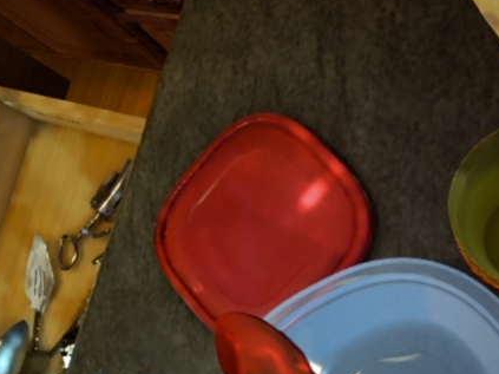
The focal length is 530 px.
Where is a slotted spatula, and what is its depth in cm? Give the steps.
Position in the image: (41, 258)
Opposite edges: (31, 351), (44, 242)
Size in pixels = √((44 − 31)² + (351 − 242)²) = 110 px
True size ≈ 14.4 cm
Distance from the camera = focal length × true size ÷ size in pixels = 530 × 14.4 ÷ 110 = 69.4 cm
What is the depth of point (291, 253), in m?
0.393
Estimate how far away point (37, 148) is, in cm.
73.6
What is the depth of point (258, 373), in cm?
29.4
